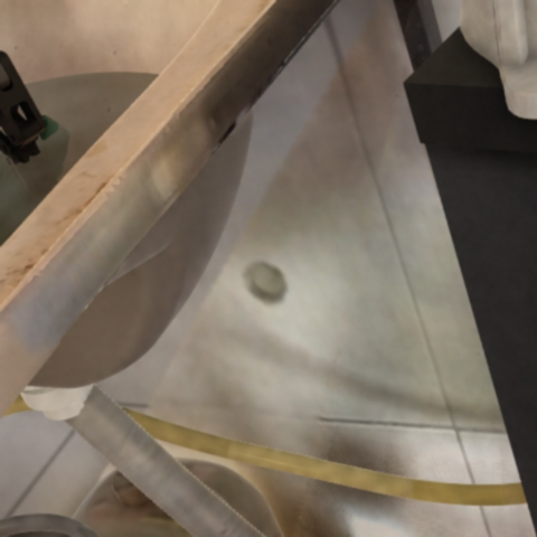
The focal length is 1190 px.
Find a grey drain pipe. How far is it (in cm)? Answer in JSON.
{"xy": [194, 505], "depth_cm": 94.9}
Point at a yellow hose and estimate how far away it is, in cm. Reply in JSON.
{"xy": [425, 493], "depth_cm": 97.7}
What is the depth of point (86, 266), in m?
0.471
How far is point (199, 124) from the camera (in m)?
0.539
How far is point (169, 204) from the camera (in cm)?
52.0
